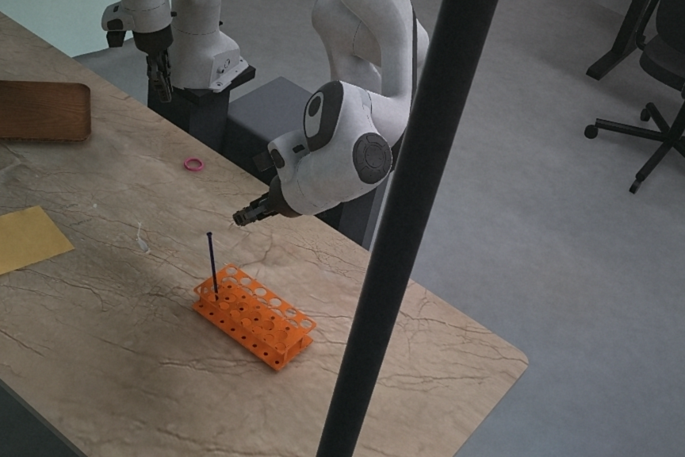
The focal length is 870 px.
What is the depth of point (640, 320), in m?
2.895
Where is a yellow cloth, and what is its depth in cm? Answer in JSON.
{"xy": [17, 246], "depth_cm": 161.0}
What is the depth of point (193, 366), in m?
1.479
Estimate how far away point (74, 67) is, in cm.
207.9
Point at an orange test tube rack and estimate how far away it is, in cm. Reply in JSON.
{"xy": [285, 342], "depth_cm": 148.5}
